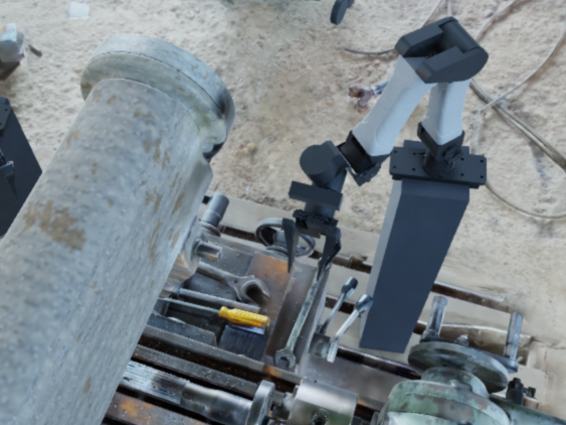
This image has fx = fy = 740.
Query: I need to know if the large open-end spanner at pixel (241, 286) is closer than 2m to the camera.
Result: yes
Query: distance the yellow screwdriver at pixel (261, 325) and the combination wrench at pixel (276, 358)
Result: 0.08m
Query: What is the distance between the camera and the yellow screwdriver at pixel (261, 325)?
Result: 1.48m
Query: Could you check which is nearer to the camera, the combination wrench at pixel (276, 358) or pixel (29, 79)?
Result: the combination wrench at pixel (276, 358)
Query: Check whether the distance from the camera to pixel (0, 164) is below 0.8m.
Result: no
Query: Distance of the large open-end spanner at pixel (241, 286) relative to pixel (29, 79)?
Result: 1.82m
